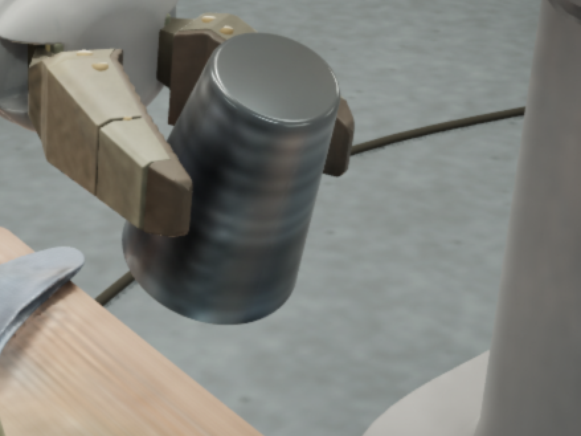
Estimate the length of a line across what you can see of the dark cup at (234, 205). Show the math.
Physical size ≈ 11.7 cm
Edge pixels: (180, 313), (313, 50)
Apparent size = √((313 - 180)² + (313 - 50)²) = 295 px
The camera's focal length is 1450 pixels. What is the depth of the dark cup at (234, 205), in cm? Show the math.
Distance = focal length × physical size / apparent size = 1450 × 11.7 / 295 = 57.5 cm
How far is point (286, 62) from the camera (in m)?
0.54
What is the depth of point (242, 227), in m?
0.55
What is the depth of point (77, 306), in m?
0.98
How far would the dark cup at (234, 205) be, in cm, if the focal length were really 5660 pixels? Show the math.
Distance = focal length × physical size / apparent size = 5660 × 11.7 / 295 = 224.5 cm
